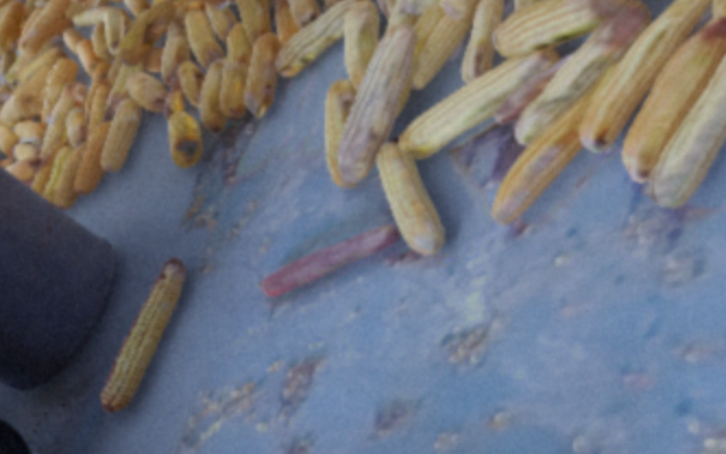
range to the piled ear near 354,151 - 97 centimeters
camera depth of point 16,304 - 118 centimeters
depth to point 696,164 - 69 centimeters
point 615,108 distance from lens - 77 centimeters
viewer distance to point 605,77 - 81 centimeters
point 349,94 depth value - 109 centimeters
